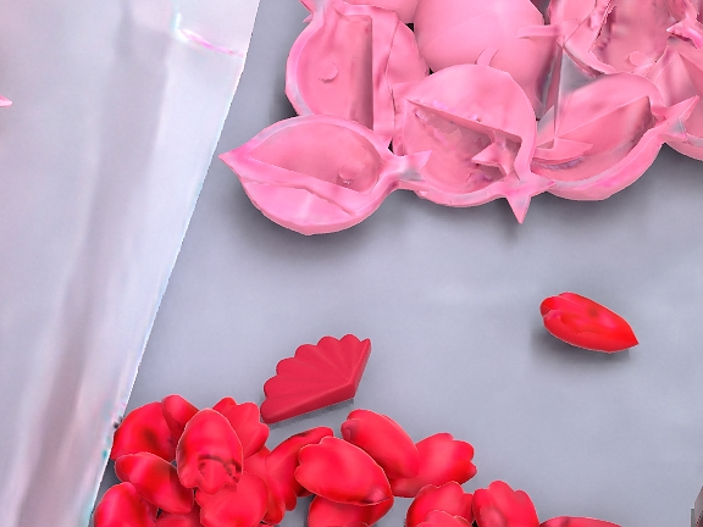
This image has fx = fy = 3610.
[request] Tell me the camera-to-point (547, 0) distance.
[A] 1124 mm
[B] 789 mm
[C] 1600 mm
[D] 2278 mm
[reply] [B]
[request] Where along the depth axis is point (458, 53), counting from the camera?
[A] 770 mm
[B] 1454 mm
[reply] [A]
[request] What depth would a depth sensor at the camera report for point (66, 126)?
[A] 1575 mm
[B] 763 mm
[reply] [B]
